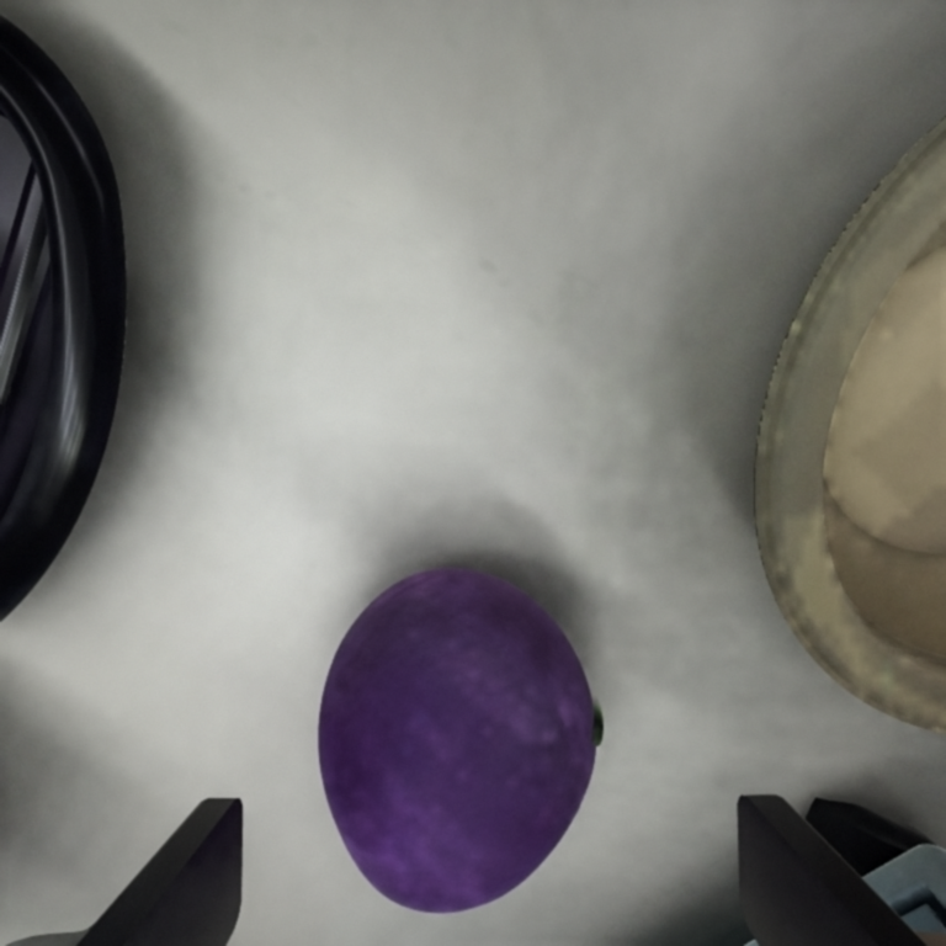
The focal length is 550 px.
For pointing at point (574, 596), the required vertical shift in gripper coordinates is up.
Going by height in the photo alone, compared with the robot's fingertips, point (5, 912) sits lower.
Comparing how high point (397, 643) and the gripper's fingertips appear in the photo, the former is higher.
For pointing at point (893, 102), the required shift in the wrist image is up.
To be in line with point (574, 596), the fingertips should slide 2.7 centimetres right.
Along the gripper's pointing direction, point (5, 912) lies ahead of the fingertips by 9.8 centimetres.
